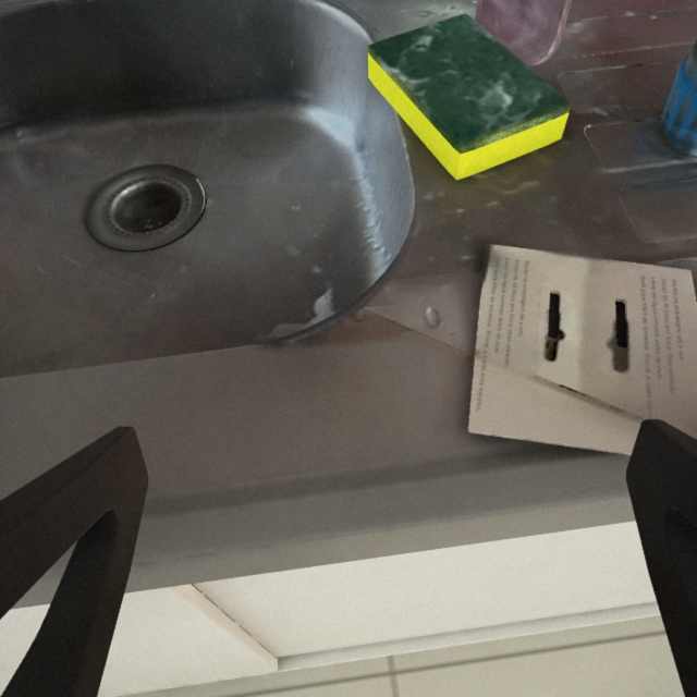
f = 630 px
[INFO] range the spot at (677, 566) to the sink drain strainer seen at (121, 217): 50.1 cm.
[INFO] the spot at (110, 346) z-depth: 43.0 cm.
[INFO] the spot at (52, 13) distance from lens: 49.5 cm.
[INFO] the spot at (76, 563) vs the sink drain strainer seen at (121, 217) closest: The spot at (76, 563).
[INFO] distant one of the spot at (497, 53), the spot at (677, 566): The spot at (497, 53).
